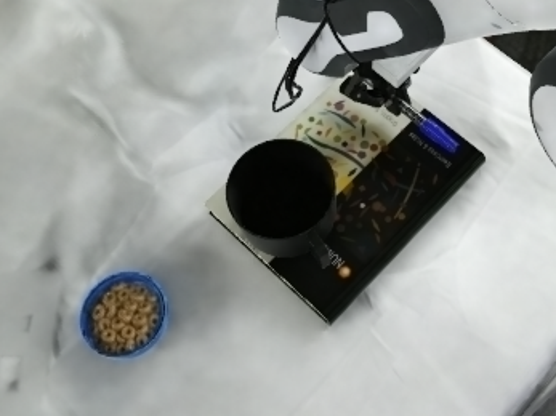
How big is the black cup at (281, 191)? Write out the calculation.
Actual size ~ 13.6 cm
Edge pixels: (273, 255), (288, 139)
Apparent size = sqrt((288 - 273)**2 + (255 - 139)**2) = 117 px
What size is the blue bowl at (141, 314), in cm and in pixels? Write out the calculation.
Actual size ~ 10.5 cm
Edge pixels: (124, 272), (124, 360)
Apparent size = 360 - 272 = 88 px
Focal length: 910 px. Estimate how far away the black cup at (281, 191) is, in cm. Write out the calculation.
Distance from the camera = focal length * actual size / apparent size = 910 * 13.6 / 117 = 105.8 cm
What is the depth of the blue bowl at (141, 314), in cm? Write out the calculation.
Distance from the camera = focal length * actual size / apparent size = 910 * 10.5 / 88 = 108.6 cm
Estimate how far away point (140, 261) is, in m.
1.12
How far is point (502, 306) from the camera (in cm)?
107.4
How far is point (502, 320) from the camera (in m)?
1.06
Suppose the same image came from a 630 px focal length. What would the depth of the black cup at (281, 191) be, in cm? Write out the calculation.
Distance from the camera = focal length * actual size / apparent size = 630 * 13.6 / 117 = 73.2 cm
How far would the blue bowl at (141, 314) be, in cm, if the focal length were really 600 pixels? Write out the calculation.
Distance from the camera = focal length * actual size / apparent size = 600 * 10.5 / 88 = 71.6 cm
